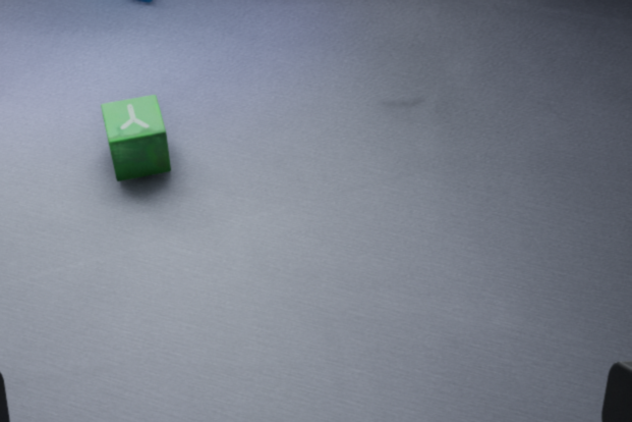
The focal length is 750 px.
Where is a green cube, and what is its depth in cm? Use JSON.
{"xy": [136, 117], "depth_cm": 38.0}
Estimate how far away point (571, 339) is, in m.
0.338
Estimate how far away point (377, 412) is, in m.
0.320
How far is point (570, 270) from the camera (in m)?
0.360
